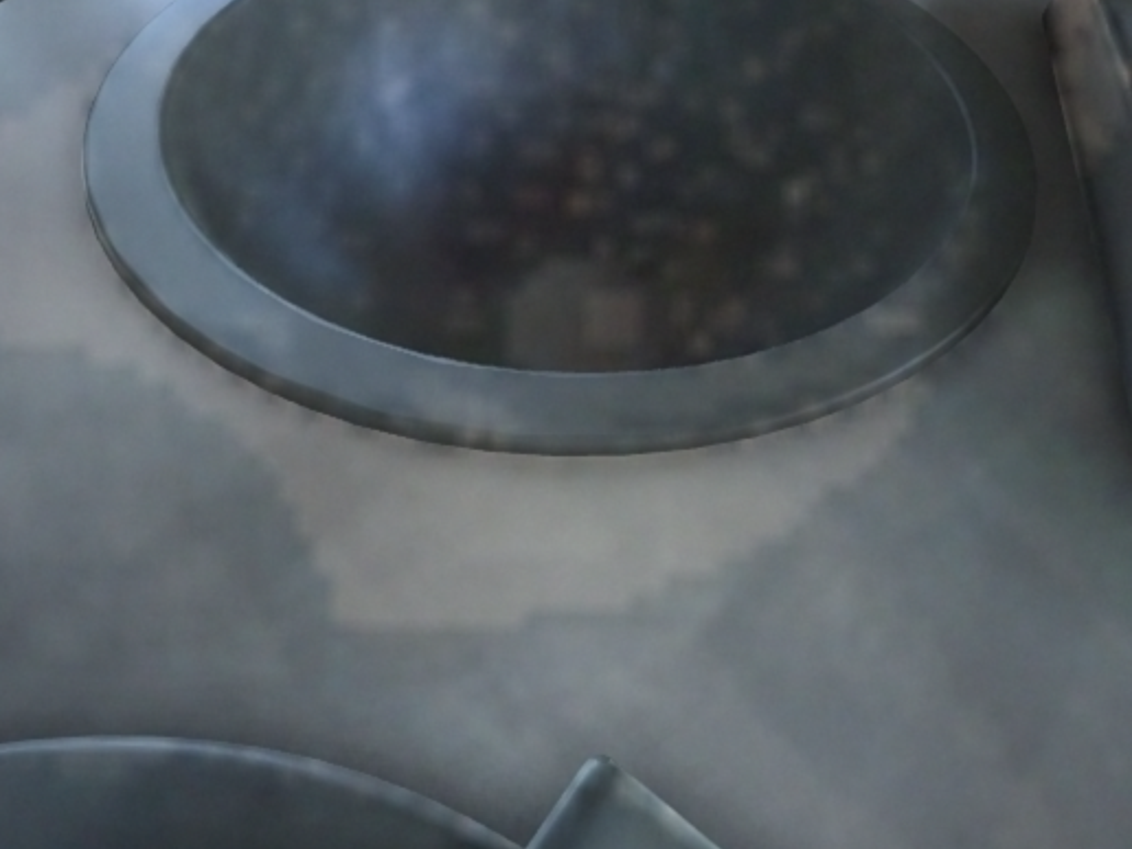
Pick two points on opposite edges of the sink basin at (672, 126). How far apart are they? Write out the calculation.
Physical span ≈ 15.1 cm
Edge pixels: (83, 178), (1037, 178)
Span in pixels = 1037 − 83 = 954 px
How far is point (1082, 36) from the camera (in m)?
0.144
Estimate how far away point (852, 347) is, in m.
0.098
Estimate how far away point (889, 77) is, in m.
0.163
